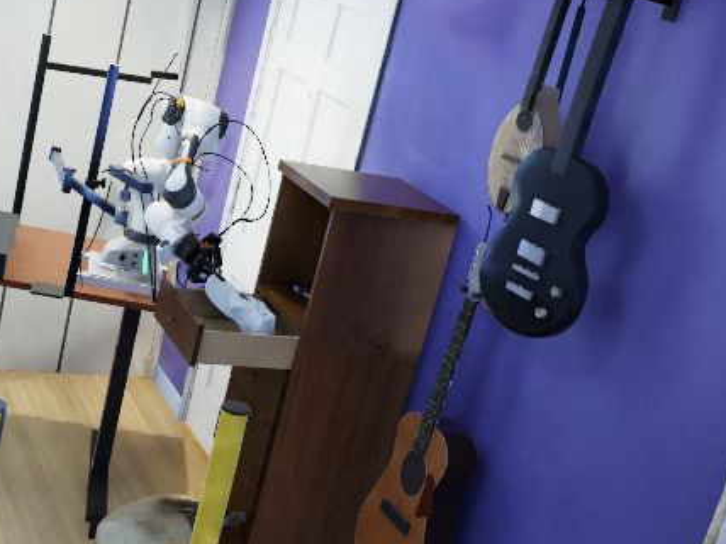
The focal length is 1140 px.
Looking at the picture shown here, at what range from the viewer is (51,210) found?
4.880m

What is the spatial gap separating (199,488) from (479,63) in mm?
2109

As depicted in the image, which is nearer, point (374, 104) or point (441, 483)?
point (441, 483)

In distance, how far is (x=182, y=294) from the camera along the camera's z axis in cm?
331.7

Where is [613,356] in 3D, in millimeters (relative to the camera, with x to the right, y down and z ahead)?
(579, 196, 2636)

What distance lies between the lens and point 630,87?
2679 mm

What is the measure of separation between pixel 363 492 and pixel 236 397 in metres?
0.477

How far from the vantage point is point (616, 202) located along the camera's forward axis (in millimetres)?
2680

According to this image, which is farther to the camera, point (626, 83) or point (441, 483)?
point (441, 483)

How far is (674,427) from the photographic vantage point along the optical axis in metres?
2.446

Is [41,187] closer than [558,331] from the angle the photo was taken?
No

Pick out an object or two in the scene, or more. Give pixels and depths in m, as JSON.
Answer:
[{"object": "black guitar", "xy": [528, 283], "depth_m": 2.638}, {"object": "mandolin", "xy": [533, 107], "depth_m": 2.777}]

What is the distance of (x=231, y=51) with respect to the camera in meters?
4.887

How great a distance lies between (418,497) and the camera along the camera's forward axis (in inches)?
118.82

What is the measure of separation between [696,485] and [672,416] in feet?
0.526

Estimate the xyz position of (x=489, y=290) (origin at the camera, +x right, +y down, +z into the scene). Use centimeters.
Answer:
(30.3, 4.5, 273.9)

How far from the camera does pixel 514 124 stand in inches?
112.18

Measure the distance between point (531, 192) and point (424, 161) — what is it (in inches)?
32.63
